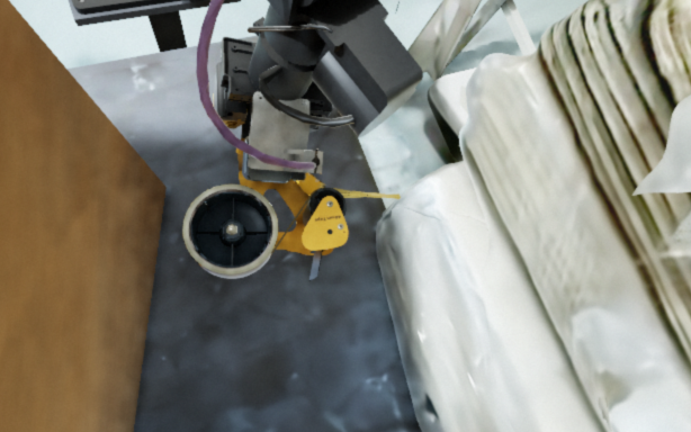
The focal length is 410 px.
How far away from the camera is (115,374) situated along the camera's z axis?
0.329 metres

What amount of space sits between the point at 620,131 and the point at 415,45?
3.003ft

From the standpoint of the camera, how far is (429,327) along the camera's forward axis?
470mm

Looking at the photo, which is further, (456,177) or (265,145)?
(456,177)

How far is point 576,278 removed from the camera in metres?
0.379

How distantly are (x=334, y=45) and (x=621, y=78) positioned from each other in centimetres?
20.9

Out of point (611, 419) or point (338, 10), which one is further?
point (611, 419)

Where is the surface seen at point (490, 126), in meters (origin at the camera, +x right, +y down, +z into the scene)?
(0.150, -0.093, 0.423)

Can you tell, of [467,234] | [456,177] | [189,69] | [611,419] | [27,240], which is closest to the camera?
[27,240]

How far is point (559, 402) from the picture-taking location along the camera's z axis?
15.92 inches

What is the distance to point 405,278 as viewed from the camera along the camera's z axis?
0.505 meters

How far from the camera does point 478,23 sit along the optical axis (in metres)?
1.264

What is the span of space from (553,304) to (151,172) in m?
0.435

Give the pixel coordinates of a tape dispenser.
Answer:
(239, 243)

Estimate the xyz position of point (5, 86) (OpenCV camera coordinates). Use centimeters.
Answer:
(-14.6, -5.6, 17.7)

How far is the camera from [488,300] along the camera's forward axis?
1.420 feet

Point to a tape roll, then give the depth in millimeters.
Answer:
[271,249], 391 millimeters

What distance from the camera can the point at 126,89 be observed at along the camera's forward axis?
1.714 feet

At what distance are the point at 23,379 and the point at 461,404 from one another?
0.414 meters
